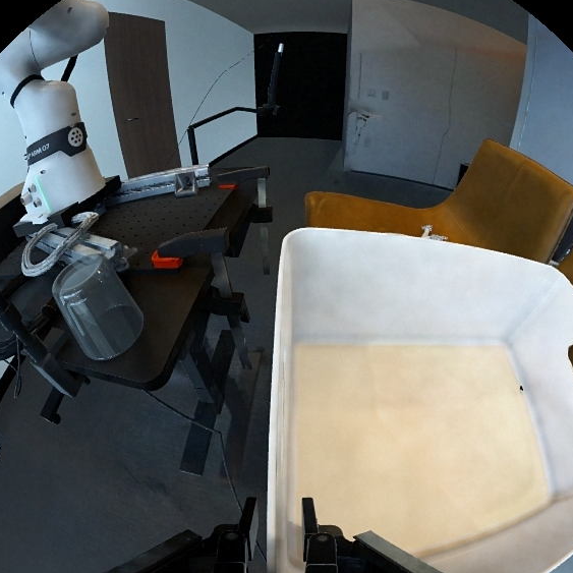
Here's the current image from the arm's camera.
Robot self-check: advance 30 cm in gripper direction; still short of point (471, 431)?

Nope

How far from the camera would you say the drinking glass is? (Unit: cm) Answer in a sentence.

The depth is 19.0 cm.

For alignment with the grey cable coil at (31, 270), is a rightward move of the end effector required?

Nope

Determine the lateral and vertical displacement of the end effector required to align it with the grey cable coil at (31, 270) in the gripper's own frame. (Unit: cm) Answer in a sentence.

Go 35.0 cm left and 19.6 cm up.

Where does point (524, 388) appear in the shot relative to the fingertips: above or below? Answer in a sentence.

Point (524, 388) appears above the fingertips in the shot.

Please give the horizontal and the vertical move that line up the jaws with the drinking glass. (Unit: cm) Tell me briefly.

15.5 cm left and 12.1 cm up.

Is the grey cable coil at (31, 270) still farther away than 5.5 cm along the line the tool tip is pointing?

Yep

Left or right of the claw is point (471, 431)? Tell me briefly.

Looks like right.

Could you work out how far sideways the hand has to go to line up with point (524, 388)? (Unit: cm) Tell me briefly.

Just about 35.8 cm right.

